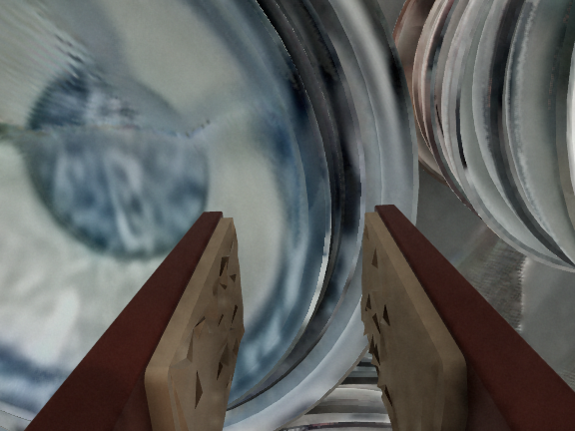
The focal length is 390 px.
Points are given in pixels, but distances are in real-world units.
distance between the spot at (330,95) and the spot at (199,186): 69 millimetres
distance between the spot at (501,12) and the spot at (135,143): 126 millimetres
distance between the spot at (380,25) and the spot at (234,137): 56 millimetres
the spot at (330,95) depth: 105 millimetres
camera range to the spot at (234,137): 129 millimetres
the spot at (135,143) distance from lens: 152 millimetres
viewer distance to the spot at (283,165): 113 millimetres
